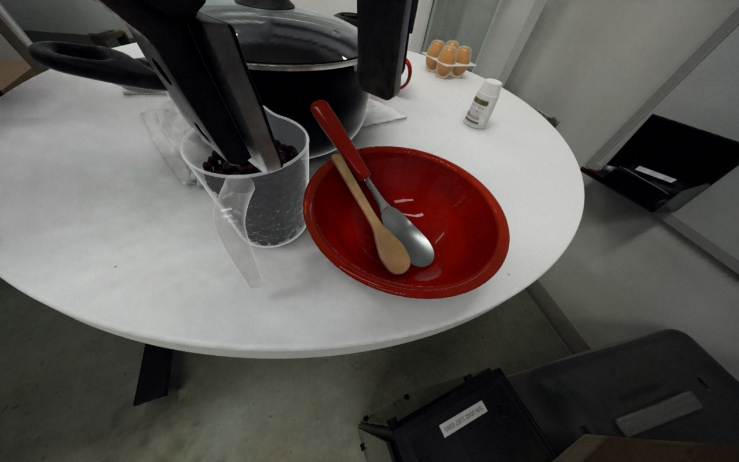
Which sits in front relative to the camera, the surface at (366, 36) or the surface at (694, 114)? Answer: surface at (366, 36)
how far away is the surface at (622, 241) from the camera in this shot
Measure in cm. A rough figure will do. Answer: 69
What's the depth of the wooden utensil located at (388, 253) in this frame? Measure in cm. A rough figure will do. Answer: 19
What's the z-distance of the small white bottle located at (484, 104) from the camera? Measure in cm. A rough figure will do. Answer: 38
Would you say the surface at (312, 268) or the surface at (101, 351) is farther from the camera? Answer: surface at (101, 351)
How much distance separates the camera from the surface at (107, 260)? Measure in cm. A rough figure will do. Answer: 18
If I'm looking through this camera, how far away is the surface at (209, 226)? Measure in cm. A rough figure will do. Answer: 21
